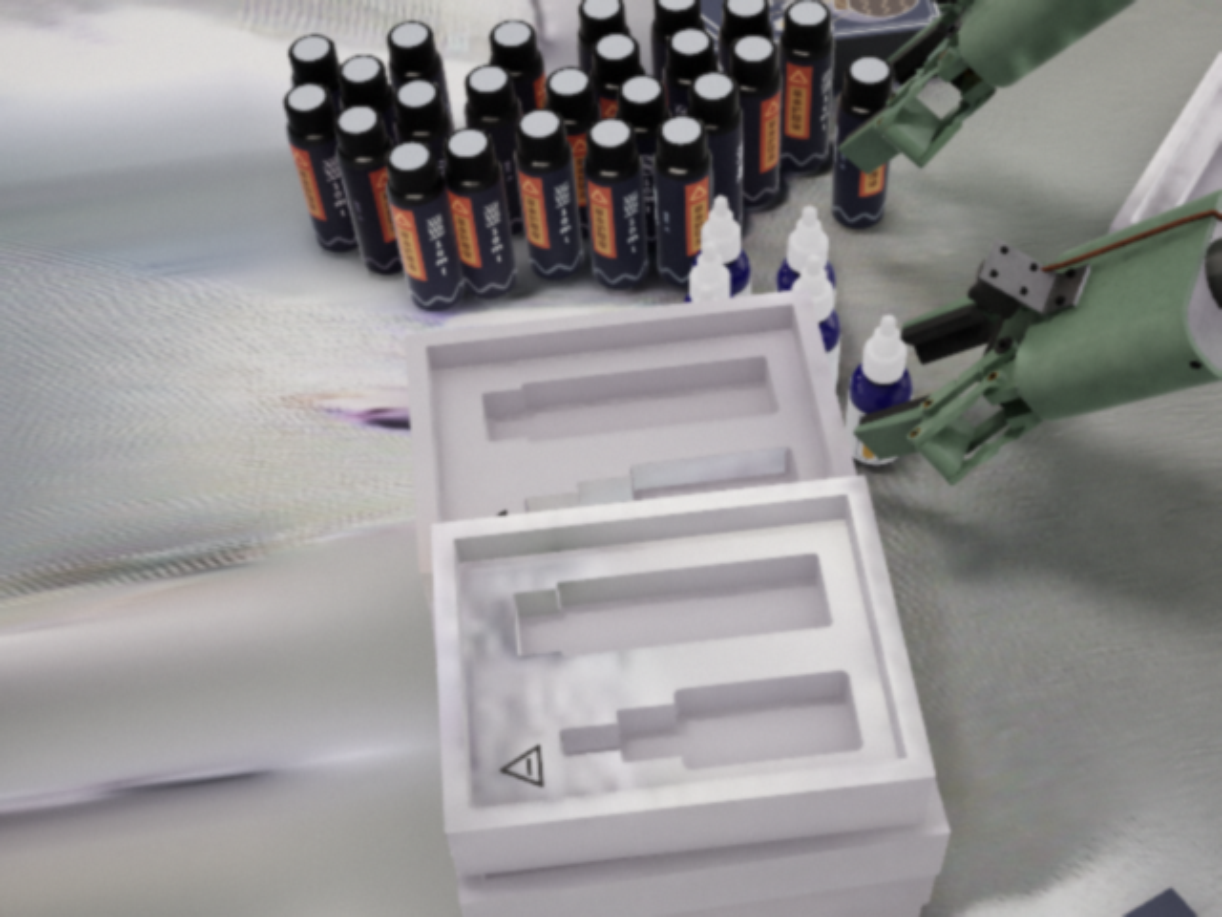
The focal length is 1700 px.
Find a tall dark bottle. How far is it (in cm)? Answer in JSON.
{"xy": [611, 253], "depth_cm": 98.4}
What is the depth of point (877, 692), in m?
0.642
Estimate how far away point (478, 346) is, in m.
0.790
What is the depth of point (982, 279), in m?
0.781
